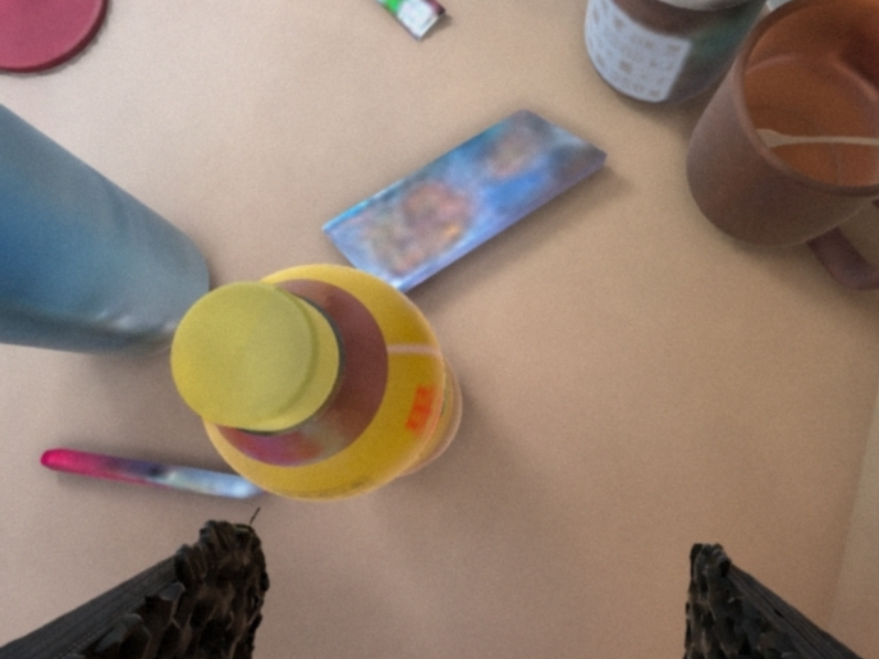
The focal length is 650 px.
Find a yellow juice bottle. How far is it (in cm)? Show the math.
Location: (398, 406)
Endpoints: (297, 498), (388, 282)
Apparent span = √((388 - 297)² + (498 - 282)²) = 234 px
Physical span ≈ 6.2 cm
Depth = focal length × physical span / apparent span = 650 × 6.2 / 234 = 17.2 cm
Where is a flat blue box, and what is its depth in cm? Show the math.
Location: (474, 173)
Endpoints: (353, 264), (571, 134)
Apparent span = √((571 - 353)² + (264 - 134)²) = 254 px
Physical span ≈ 13.4 cm
Depth = focal length × physical span / apparent span = 650 × 13.4 / 254 = 34.3 cm
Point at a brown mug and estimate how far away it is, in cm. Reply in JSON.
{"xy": [781, 69], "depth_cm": 32.4}
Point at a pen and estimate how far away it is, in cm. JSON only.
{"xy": [113, 468], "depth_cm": 32.0}
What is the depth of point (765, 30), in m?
0.271
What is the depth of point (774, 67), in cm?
32.0
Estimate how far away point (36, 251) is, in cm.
21.9
